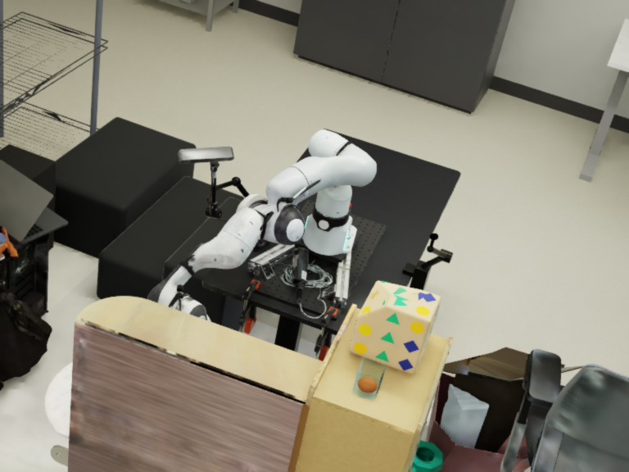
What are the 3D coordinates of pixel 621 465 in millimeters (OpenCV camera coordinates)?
(883, 659, 2897)

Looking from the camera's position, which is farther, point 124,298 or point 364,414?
point 124,298

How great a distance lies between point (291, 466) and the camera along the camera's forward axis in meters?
2.543

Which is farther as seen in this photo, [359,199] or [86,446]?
[359,199]

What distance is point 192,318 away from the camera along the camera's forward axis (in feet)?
8.527

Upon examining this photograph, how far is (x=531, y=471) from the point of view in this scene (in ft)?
9.976

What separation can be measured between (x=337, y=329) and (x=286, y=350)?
56.8 cm

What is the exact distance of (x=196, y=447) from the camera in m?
2.613

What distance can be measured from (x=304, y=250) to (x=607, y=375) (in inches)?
42.59

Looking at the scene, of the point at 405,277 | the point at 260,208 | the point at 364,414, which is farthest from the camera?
the point at 405,277

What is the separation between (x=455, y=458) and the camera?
345.9 cm

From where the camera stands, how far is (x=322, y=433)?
8.068 feet

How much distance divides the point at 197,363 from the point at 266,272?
0.799m

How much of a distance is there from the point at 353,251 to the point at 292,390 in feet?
3.538

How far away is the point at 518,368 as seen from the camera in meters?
3.359

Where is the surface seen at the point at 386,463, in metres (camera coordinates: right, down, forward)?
(0.174, 0.551, 2.441)

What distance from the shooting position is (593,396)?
9.032 ft
